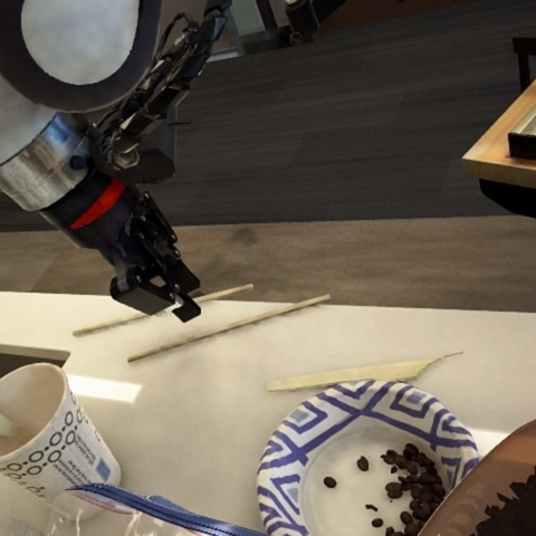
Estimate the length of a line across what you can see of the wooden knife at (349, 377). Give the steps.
Physical size ≈ 13.4 cm
Edge pixels: (268, 390), (427, 366)
Size in pixels = √((427 − 268)² + (390 − 366)²) = 161 px
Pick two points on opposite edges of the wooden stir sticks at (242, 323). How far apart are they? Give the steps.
Physical size ≈ 21.4 cm
Edge pixels: (127, 359), (329, 297)
Size in pixels = √((329 − 127)² + (359 − 297)²) = 211 px
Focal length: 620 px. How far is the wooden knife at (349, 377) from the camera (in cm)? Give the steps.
Depth = focal length × physical size ÷ size in pixels = 620 × 13.4 ÷ 161 = 51.6 cm
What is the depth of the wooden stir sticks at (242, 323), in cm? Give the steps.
Depth = focal length × physical size ÷ size in pixels = 620 × 21.4 ÷ 211 = 62.9 cm
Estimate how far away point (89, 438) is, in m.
0.492
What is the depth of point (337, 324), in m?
0.574
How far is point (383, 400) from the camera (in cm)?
46.1
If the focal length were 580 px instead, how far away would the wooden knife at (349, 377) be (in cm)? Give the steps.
Depth = focal length × physical size ÷ size in pixels = 580 × 13.4 ÷ 161 = 48.3 cm
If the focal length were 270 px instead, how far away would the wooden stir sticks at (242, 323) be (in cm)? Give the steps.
Depth = focal length × physical size ÷ size in pixels = 270 × 21.4 ÷ 211 = 27.4 cm
